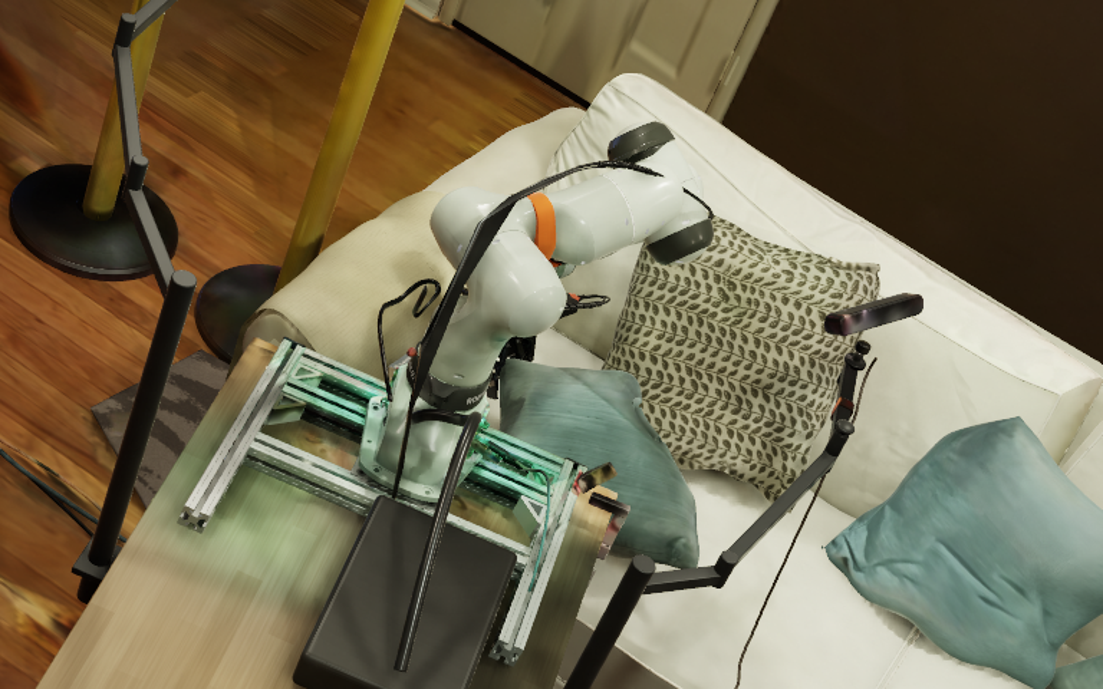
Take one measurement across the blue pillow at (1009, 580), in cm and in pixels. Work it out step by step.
Real size: about 38.7 cm
Endpoints: (909, 472), (1065, 640)
Size in pixels = sqrt((1065 - 909)^2 + (640 - 472)^2) = 229 px
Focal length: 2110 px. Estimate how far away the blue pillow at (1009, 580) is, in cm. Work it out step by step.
Depth = focal length * real size / size in pixels = 2110 * 38.7 / 229 = 356.6 cm
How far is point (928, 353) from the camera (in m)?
3.750
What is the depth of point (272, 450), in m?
3.027
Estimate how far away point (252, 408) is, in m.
3.078
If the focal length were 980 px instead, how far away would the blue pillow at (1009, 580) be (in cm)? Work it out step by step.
Depth = focal length * real size / size in pixels = 980 * 38.7 / 229 = 165.6 cm
